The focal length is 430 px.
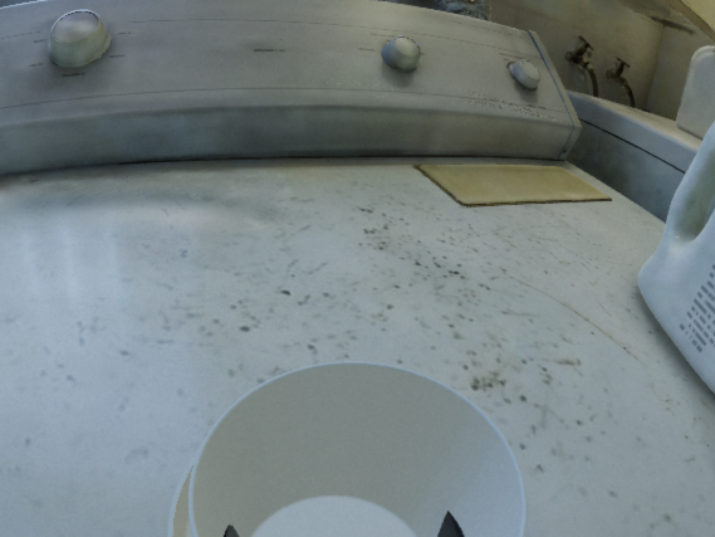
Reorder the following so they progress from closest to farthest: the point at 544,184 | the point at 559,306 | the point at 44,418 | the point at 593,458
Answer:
the point at 44,418 → the point at 593,458 → the point at 559,306 → the point at 544,184

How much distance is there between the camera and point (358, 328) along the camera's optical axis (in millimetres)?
210

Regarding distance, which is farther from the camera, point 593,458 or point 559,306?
point 559,306

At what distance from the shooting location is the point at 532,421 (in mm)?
171

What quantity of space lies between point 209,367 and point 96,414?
5.3 cm

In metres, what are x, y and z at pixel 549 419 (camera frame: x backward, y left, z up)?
(-0.172, -0.088, -0.068)

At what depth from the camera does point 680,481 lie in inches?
5.53

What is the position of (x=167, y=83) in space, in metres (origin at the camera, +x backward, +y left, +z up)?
(-0.320, 0.162, 0.160)

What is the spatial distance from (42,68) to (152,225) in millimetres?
213

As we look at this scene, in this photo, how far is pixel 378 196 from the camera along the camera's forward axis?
347 mm

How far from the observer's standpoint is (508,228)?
330mm

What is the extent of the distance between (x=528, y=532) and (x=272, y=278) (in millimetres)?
178

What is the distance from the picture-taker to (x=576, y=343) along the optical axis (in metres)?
0.219

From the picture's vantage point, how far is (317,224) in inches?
11.57

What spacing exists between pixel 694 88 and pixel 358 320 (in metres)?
0.835

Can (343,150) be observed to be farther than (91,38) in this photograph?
Yes

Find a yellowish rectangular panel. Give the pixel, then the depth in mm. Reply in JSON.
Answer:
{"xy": [486, 189], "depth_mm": 387}

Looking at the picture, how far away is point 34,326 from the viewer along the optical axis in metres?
0.163
